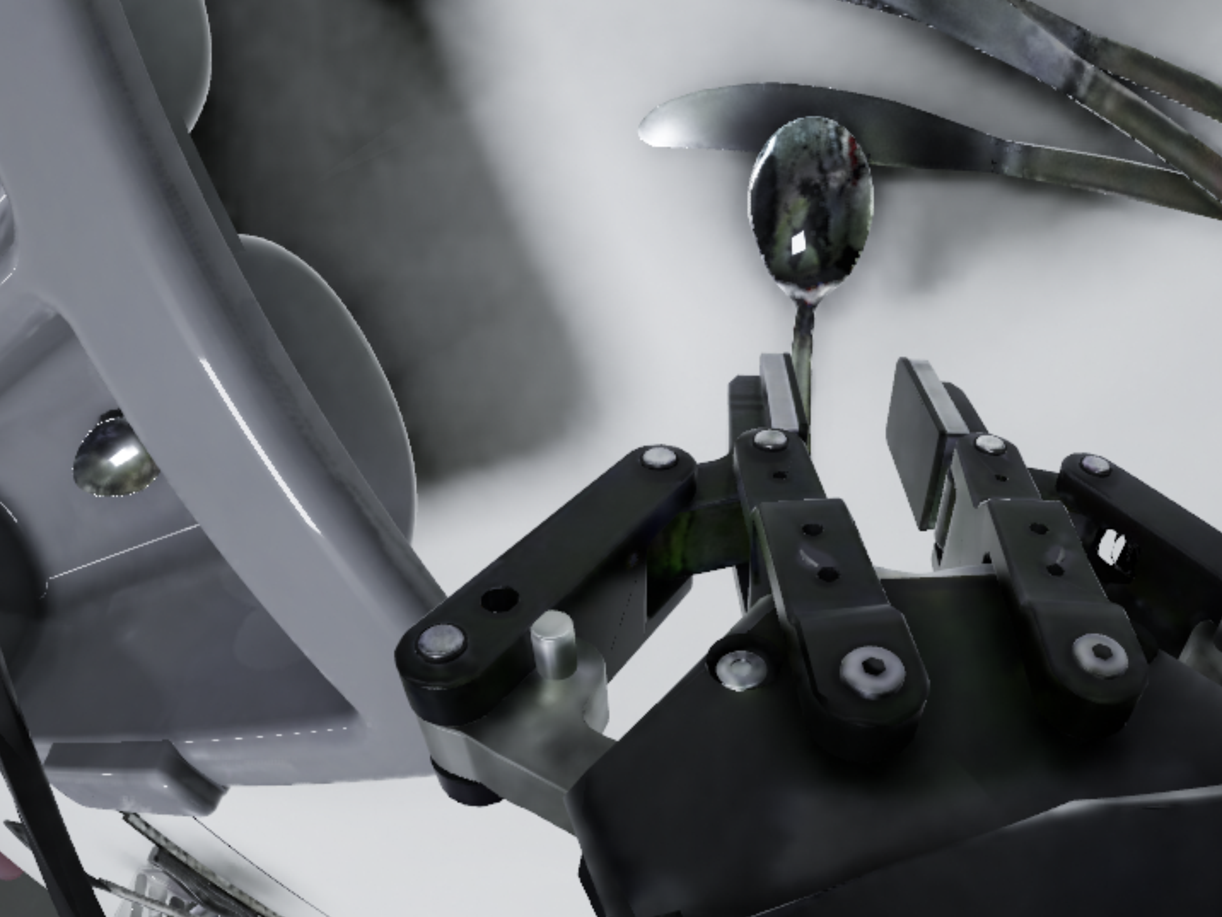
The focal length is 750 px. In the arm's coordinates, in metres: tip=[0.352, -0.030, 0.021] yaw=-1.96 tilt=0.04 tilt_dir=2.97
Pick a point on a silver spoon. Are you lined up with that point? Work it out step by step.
Silver spoon: pixel (794, 204)
Spot straight below the gripper: (814, 324)
Offset right in the picture: about -0.010 m
Offset up in the picture: about 0.037 m
Picture right, in the arm's axes = (cos(yaw), sin(yaw)) = (cos(-1.96), sin(-1.96)) = (-0.379, -0.925)
Picture up, in the arm's axes = (-sin(yaw), cos(yaw)) = (0.925, -0.379)
Move = offset right * picture right + offset up * picture up = -0.010 * (-0.379, -0.925) + 0.037 * (0.925, -0.379) = (0.038, -0.005) m
Target = tip + move = (0.352, -0.030) + (0.038, -0.005) = (0.390, -0.035) m
Length of the move = sqrt(0.038^2 + (-0.005)^2) = 0.038 m
Lined up (within 0.02 m)? 0.038 >= 0.02, so no
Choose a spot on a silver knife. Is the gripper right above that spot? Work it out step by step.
Silver knife: pixel (1207, 101)
Spot straight below the gripper: (814, 324)
Offset right in the picture: about 0.108 m
Offset up in the picture: about 0.078 m
Picture right, in the arm's axes = (cos(yaw), sin(yaw)) = (cos(-1.96), sin(-1.96)) = (-0.379, -0.925)
Picture up, in the arm's axes = (-sin(yaw), cos(yaw)) = (0.925, -0.379)
Move = offset right * picture right + offset up * picture up = 0.108 * (-0.379, -0.925) + 0.078 * (0.925, -0.379) = (0.031, -0.129) m
Target = tip + move = (0.352, -0.030) + (0.031, -0.129) = (0.383, -0.159) m
Length of the move = sqrt(0.031^2 + (-0.129)^2) = 0.133 m
Lined up (within 0.02 m)? 0.133 >= 0.02, so no
